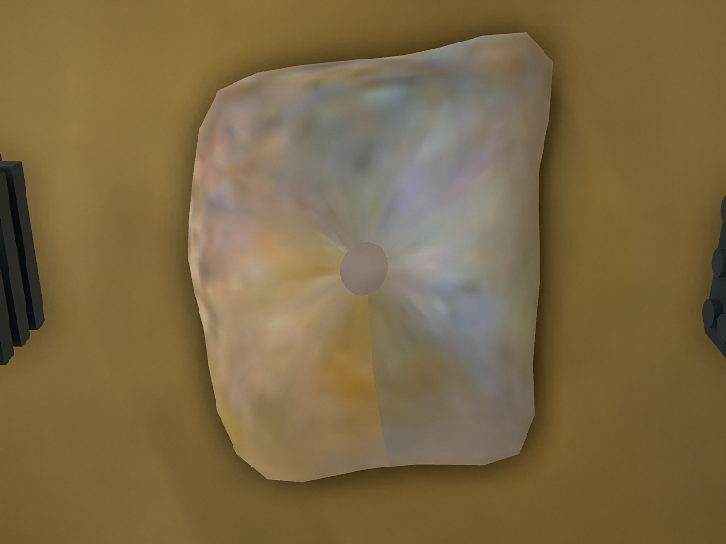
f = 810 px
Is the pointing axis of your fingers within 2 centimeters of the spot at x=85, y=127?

nope

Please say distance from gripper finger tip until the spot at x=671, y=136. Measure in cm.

around 4.5 centimeters

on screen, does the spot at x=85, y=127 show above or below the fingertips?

above

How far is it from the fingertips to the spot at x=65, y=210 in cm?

around 4.5 centimeters

